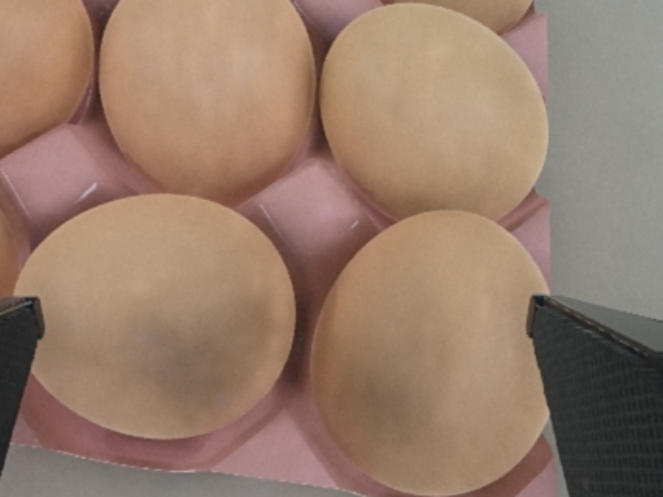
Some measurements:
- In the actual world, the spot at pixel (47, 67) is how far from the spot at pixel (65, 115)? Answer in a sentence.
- The vector from the spot at pixel (47, 67) to the spot at pixel (65, 115) has a length of 0.015 metres.
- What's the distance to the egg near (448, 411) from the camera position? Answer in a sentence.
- Seen from the camera, the egg near (448, 411) lies at a depth of 0.112 metres.
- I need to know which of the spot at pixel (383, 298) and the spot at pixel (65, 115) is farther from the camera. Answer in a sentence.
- Seen from the camera, of the spot at pixel (383, 298) and the spot at pixel (65, 115) the further one is the spot at pixel (65, 115).
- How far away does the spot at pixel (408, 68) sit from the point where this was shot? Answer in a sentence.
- The camera sees the spot at pixel (408, 68) at a depth of 0.126 metres.
